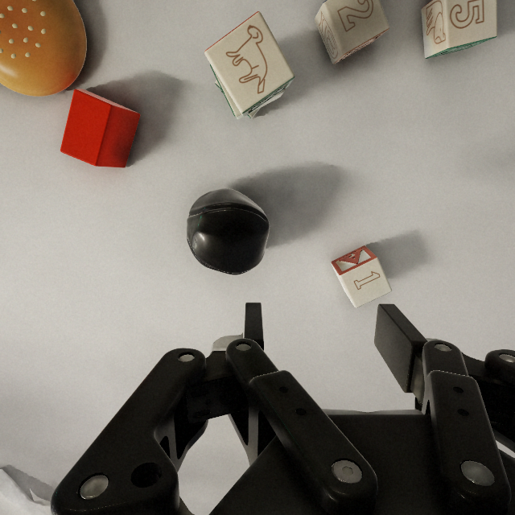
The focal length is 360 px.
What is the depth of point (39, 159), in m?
0.26
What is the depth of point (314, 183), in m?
0.27
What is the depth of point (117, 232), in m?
0.28
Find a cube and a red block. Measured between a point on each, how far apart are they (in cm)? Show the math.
Cube: at (372, 279), depth ≈ 26.1 cm
Red block: at (93, 123), depth ≈ 22.2 cm
Offset in the image plane ≈ 20.9 cm
Depth offset = 26.1 − 22.2 = 3.9 cm
Straight-line distance = √(offset in the image plane² + depth offset²) = √(20.9² + 3.9²) = 21.3 cm
